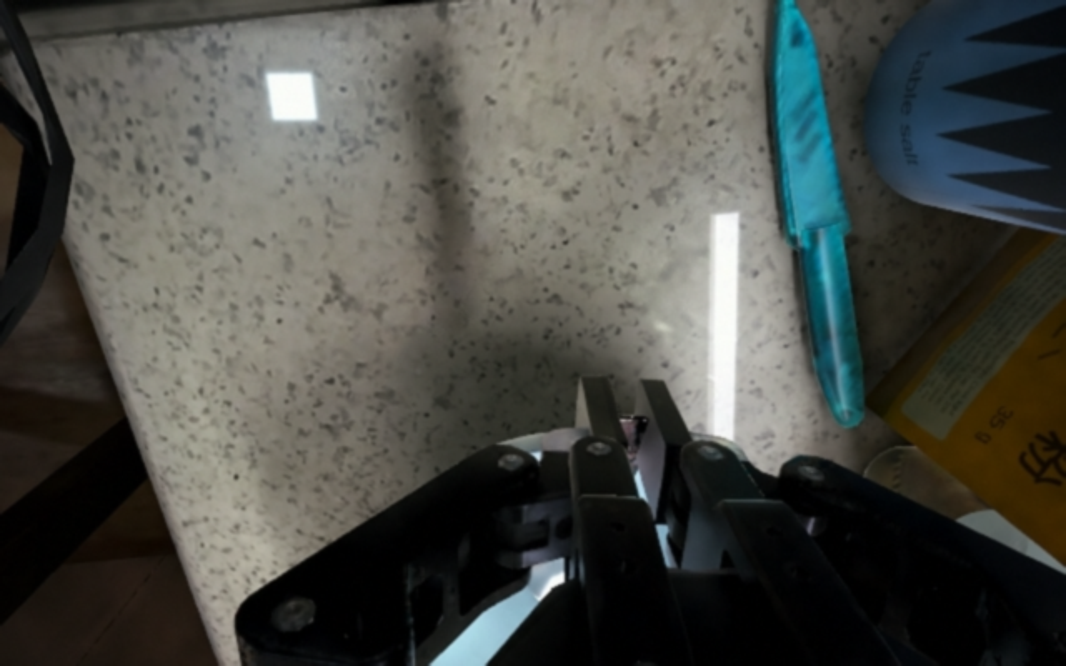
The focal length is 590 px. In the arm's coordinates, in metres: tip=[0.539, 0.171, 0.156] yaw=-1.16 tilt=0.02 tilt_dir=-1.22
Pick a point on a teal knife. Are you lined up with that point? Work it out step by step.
Teal knife: at (831, 273)
Where the gripper would land: (581, 303)
Error right in the image ≈ 0.102 m
Error up in the image ≈ 0.021 m
Image right, in the arm's axes = (cos(yaw), sin(yaw)) = (cos(-1.16), sin(-1.16)) = (0.399, -0.917)
Image up, in the arm's axes = (-sin(yaw), cos(yaw)) = (0.917, 0.399)
Move = error right · image right + error up · image up = 0.102 · (0.399, -0.917) + 0.021 · (0.917, 0.399) = (0.060, -0.085) m
New position = tip + move = (0.539, 0.171) + (0.060, -0.085) = (0.599, 0.086) m
Distance to move = √(0.060² + (-0.085)²) = 0.104 m
Lined up (within 0.02 m)? 0.104 ≥ 0.02, so no
